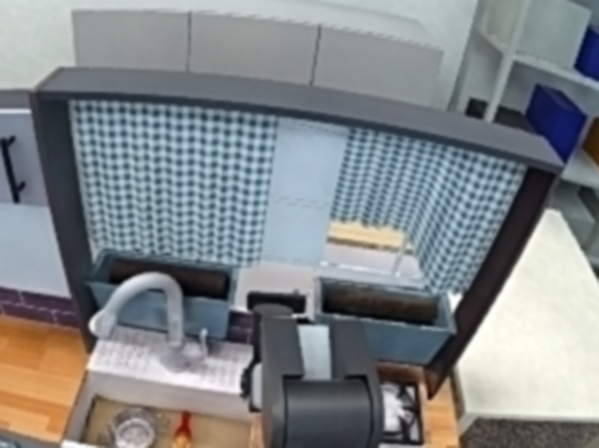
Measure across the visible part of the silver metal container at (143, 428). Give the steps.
True size ≈ 10.2 cm
Opposite edges: (106, 432), (159, 432)
Size in pixels = 159 - 106 = 53 px
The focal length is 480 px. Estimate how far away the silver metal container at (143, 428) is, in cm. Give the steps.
Distance = focal length * true size / size in pixels = 480 * 10.2 / 53 = 92.4 cm
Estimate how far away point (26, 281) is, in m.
0.835
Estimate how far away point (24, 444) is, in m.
0.815
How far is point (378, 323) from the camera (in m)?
0.778
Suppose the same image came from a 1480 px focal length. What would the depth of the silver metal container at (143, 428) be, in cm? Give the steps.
Distance = focal length * true size / size in pixels = 1480 * 10.2 / 53 = 284.8 cm
